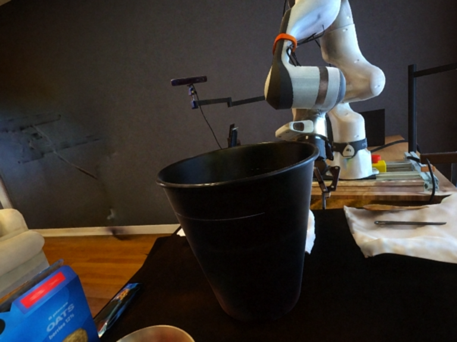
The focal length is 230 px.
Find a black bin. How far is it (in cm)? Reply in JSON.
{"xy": [229, 189], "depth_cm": 28.3}
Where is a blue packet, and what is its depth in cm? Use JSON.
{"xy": [112, 316], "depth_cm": 44.4}
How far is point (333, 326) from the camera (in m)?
0.36
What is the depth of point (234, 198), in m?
0.29
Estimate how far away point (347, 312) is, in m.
0.38
